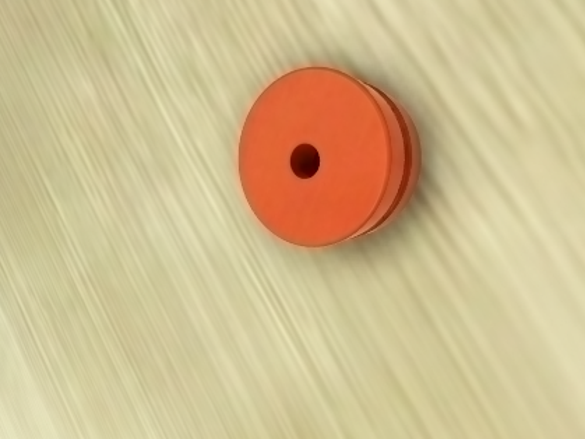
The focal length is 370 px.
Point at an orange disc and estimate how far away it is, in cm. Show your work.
Pixel: (326, 119)
Edge pixels: (321, 67), (321, 247)
Span in pixels = 247 - 67 = 180 px
Physical span ≈ 3.5 cm
Depth = focal length * physical span / span in pixels = 370 * 3.5 / 180 = 7.2 cm
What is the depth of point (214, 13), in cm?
10.5
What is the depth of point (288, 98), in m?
0.075
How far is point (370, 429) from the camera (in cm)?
10.4
